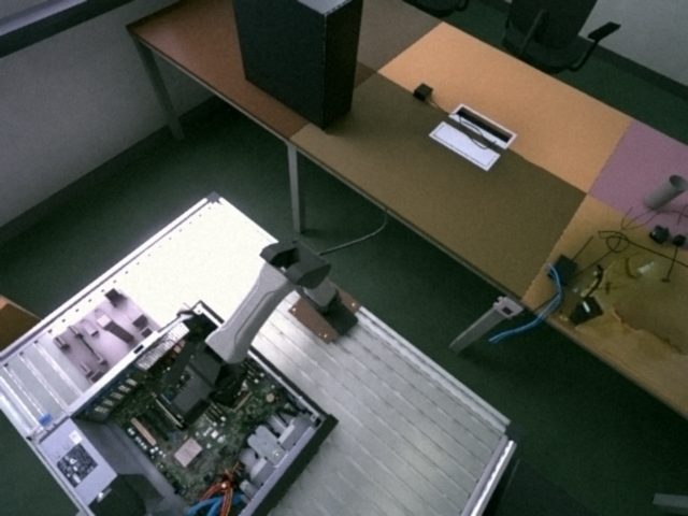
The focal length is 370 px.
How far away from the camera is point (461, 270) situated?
215.3 cm

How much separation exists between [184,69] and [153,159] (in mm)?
855

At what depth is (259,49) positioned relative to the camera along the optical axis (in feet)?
4.788

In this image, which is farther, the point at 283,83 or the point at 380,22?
the point at 380,22

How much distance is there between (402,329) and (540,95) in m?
1.320

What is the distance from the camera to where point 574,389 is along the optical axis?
6.151ft

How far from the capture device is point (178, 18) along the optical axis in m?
1.843

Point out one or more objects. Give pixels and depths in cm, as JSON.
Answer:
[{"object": "grey hollow cylinder", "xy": [661, 198], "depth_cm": 142.9}]

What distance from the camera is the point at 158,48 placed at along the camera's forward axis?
172.3cm

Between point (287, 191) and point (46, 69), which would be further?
point (287, 191)

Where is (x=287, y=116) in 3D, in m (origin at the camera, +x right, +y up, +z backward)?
(-0.238, 0.596, -1.577)

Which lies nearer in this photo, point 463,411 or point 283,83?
point 463,411

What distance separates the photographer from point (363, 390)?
3.284ft

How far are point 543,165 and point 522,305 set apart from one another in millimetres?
644

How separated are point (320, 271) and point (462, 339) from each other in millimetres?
1259

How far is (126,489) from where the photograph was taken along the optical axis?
0.720 metres

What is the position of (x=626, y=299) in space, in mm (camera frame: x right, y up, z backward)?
(967, -142, -1282)

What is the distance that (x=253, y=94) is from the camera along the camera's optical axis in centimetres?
162.6
